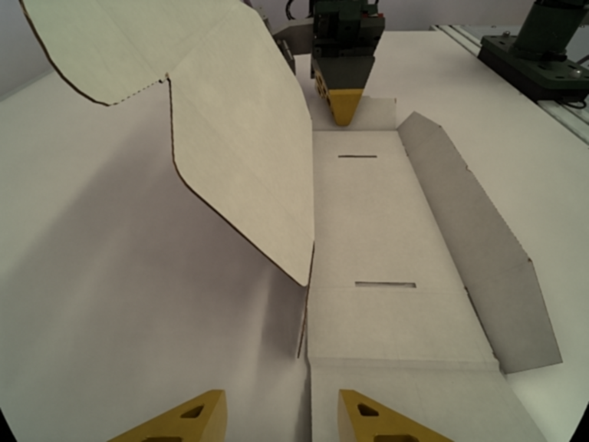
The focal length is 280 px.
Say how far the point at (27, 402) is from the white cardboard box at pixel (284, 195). roughly 16.2 cm
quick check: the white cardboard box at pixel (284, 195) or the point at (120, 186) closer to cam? the white cardboard box at pixel (284, 195)
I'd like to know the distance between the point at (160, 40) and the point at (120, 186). roughly 19.5 cm
